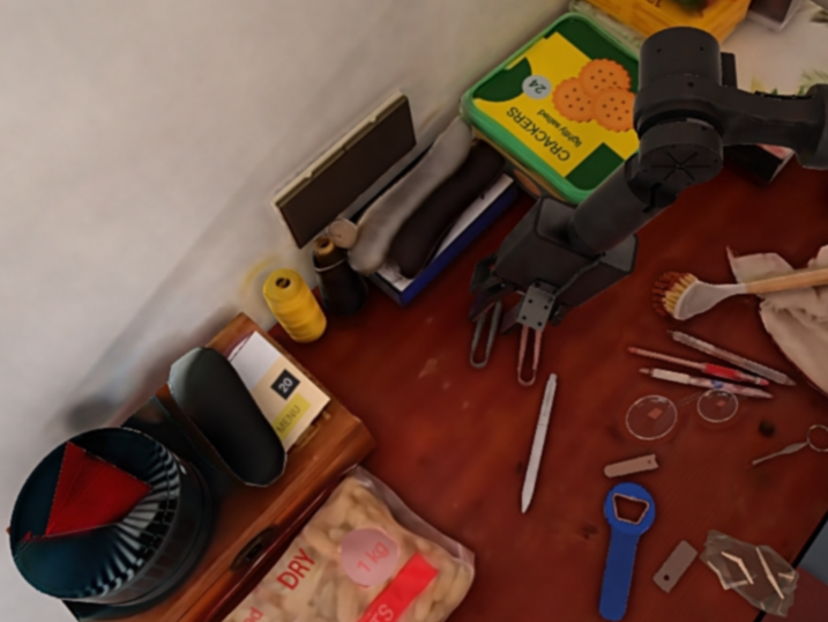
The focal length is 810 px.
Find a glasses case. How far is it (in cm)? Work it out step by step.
Position in the image: (203, 405)
Endpoints: (204, 436), (253, 399)
Span in pixels = sqrt((253 - 204)^2 + (436 - 399)^2) = 61 px
Physical span: about 5.1 cm
Depth = focal length * physical span / span in pixels = 810 * 5.1 / 61 = 67.7 cm
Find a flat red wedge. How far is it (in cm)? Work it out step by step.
Position in the image: (80, 502)
Endpoints: (56, 488), (135, 507)
Span in pixels = sqrt((135 - 56)^2 + (507 - 488)^2) = 81 px
Physical span: about 6.6 cm
Depth = focal length * physical span / span in pixels = 810 * 6.6 / 81 = 66.0 cm
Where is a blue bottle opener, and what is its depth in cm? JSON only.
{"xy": [619, 528], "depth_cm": 77.2}
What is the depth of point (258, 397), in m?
0.756
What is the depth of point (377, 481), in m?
0.788
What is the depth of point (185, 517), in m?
0.654
